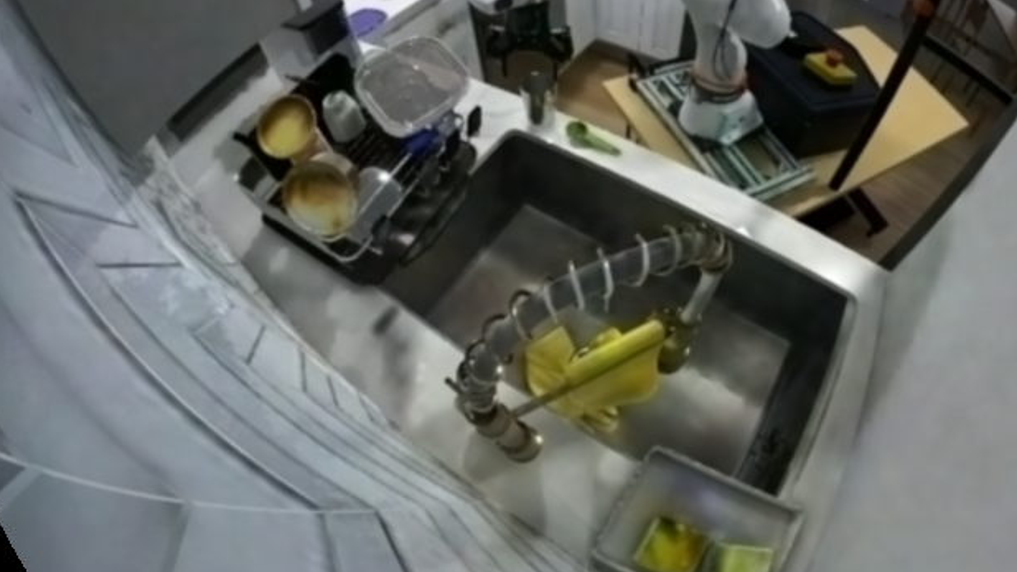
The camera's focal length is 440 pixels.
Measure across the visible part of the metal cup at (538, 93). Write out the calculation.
Actual size: about 11.2 cm
Edge pixels: (538, 72), (538, 130)
Apparent size = 130 - 72 = 58 px
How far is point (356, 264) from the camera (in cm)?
67.9
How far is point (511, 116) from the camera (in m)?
0.869
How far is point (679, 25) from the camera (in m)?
1.988
